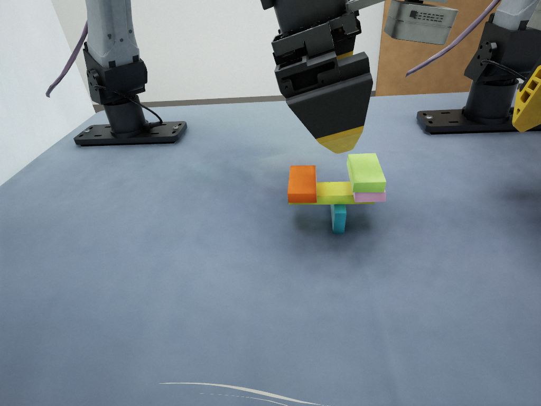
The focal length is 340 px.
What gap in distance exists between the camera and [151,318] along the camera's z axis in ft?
0.982

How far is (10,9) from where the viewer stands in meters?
0.578

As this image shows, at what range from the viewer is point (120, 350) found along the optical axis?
0.906 feet

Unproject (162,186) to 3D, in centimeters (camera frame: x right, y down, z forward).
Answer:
(-15.5, -2.4, 48.4)

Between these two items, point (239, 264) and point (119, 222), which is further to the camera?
point (119, 222)

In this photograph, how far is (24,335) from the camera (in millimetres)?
295

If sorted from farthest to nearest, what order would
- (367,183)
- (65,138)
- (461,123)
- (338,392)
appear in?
(65,138)
(461,123)
(367,183)
(338,392)

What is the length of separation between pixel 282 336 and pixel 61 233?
1.013ft

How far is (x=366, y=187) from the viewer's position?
0.331 meters

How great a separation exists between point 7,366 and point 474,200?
1.617 ft

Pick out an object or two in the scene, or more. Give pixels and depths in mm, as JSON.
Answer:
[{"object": "teal block", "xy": [339, 220], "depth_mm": 358}, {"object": "pink block", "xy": [363, 195], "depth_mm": 338}, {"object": "orange block", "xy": [298, 175], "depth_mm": 375}, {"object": "light green block", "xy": [361, 167], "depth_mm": 352}]

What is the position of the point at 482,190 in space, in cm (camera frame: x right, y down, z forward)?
(26.3, -1.6, 41.6)

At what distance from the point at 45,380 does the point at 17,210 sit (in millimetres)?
298

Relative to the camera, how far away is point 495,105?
1.693ft

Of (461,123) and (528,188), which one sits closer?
(528,188)

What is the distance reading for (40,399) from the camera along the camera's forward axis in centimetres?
24.8

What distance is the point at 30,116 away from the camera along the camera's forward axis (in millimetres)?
613

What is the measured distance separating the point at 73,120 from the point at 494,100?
2.653 ft
